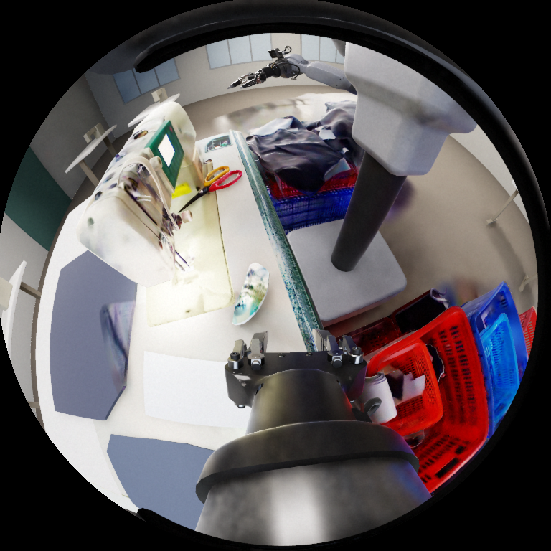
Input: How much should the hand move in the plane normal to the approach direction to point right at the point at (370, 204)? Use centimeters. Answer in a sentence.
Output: The sideways and vertical offset from the gripper's axis to the point at (370, 204) is 23.7 cm right and 26.3 cm up.
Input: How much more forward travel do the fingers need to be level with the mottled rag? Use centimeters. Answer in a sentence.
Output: Looking down the gripper's axis, the fingertips are behind the mottled rag by 5.4 cm.
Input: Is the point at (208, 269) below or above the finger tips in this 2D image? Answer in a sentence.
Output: The point at (208, 269) appears above the finger tips in the 2D image.
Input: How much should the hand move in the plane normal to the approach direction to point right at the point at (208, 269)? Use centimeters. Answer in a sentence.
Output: To line the gripper up with the point at (208, 269) in its own frame, it should move 14.7 cm left and 7.9 cm up.
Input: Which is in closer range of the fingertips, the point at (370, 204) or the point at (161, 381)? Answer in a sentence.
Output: Of the point at (370, 204) and the point at (161, 381), the fingers are closer to the point at (161, 381).
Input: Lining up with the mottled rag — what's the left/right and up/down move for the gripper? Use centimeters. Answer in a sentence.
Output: Lining up the fingers on the mottled rag means moving them 4.5 cm left and 5.0 cm up.
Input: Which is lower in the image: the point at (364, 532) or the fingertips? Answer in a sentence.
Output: In the image, the point at (364, 532) appears lower than the fingertips.
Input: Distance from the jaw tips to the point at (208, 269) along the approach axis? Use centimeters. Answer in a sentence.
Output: Moving straight along its axis, the tool tip reaches the level of the point at (208, 269) after 11.1 cm.
